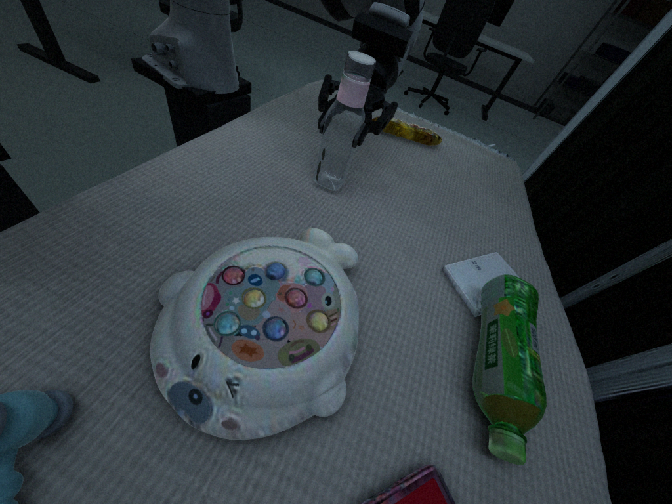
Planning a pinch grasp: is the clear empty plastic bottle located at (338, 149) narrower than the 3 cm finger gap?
No
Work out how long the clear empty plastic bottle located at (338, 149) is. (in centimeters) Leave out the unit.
17.7
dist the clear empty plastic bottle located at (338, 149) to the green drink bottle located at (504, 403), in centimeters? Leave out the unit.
40.2
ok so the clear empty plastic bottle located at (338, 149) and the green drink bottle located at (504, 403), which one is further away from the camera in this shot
clear empty plastic bottle
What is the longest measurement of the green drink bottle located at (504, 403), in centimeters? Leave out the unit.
19.1
